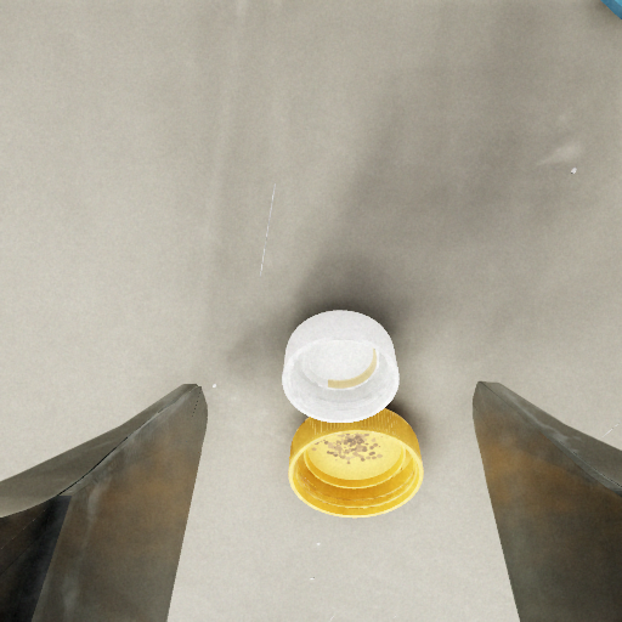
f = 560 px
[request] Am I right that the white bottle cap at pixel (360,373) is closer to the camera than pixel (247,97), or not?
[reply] no
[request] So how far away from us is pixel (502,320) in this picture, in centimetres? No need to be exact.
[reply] 15 centimetres
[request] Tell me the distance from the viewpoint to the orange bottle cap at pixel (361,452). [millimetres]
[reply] 179 millimetres
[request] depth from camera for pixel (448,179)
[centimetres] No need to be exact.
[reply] 13 centimetres
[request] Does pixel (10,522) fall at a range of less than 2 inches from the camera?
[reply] no
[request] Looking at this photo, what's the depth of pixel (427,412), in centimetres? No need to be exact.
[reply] 17 centimetres
